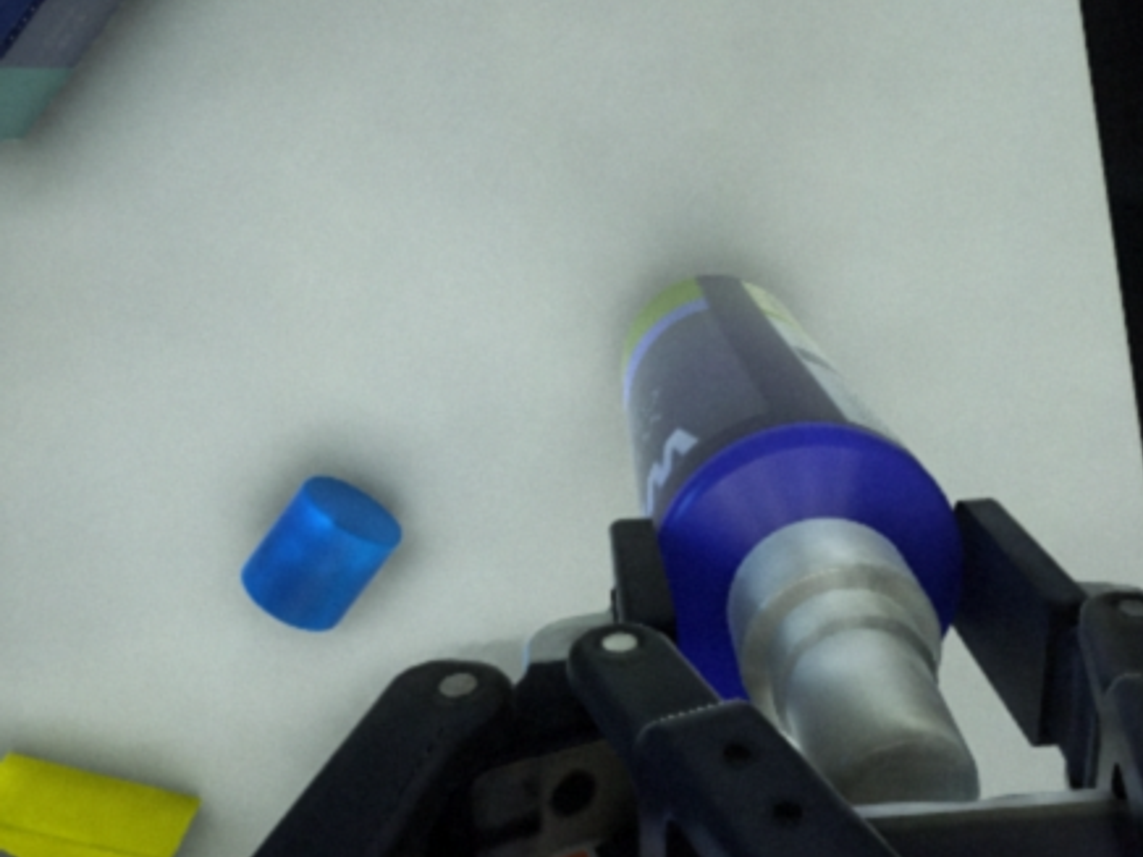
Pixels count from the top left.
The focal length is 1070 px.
(1) What is the length of the blue toy block at 347,554 at its widest or tallest, whichever is longer?
Solution: 1.7 inches
(2) Is the width of the blue toy block at 347,554 above 0.6 inches? (yes/no)
Solution: yes
(3) What's the distance to the blue toy block at 347,554 from the camera position?
Solution: 11.3 inches
